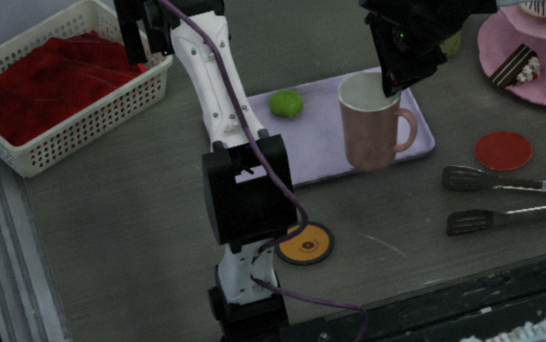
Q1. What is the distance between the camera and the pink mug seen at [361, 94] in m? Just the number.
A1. 2.48

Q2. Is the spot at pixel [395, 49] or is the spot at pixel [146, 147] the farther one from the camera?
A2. spot at pixel [146, 147]

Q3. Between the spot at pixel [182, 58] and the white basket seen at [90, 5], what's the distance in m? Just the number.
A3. 0.80

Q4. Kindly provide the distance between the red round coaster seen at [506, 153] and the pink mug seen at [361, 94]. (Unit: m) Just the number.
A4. 0.29

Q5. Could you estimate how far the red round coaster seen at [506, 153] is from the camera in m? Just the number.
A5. 2.66

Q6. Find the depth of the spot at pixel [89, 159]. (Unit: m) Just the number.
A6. 2.73

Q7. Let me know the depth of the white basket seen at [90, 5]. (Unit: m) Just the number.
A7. 2.89

